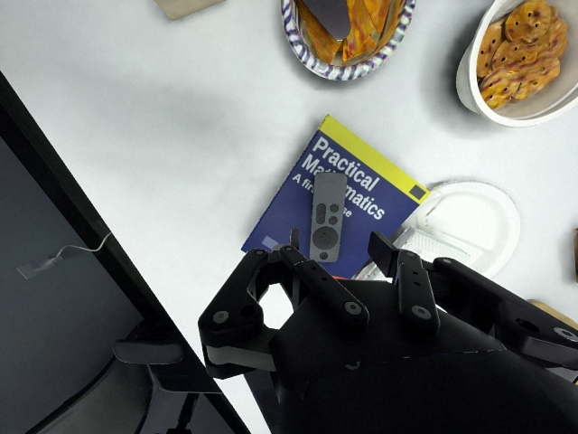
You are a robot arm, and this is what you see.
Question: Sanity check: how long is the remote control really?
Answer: It's about 5 inches long.

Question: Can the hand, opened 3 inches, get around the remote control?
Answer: Yep

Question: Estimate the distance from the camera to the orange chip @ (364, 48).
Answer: 9 inches, roughly.

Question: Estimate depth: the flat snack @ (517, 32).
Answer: It's 8 inches away.

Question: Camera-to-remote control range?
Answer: Around 11 inches.

